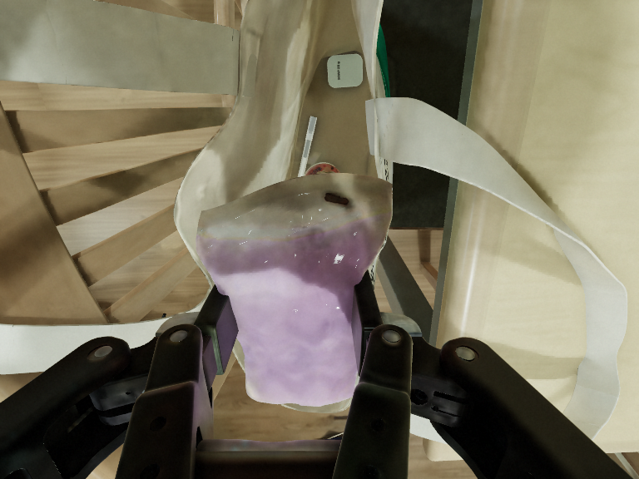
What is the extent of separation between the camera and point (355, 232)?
0.348 feet

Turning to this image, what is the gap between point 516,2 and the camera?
0.601 feet

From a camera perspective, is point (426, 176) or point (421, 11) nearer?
point (421, 11)

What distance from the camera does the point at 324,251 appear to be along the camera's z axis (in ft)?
0.346

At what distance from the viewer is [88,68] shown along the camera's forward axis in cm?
12.3

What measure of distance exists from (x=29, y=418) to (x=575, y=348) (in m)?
0.379

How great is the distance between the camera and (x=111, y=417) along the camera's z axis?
83 millimetres

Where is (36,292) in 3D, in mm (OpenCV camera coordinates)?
(-160, 30, 174)

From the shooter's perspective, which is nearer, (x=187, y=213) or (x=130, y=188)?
(x=187, y=213)

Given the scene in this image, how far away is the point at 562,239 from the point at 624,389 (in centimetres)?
22.5

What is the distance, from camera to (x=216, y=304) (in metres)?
0.104

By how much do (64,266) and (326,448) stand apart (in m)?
0.207

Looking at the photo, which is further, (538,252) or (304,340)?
(538,252)

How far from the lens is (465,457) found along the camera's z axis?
0.080 meters

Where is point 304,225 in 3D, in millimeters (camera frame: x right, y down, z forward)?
(-5, -5, 103)

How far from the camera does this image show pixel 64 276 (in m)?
0.190

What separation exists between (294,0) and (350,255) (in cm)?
19.0

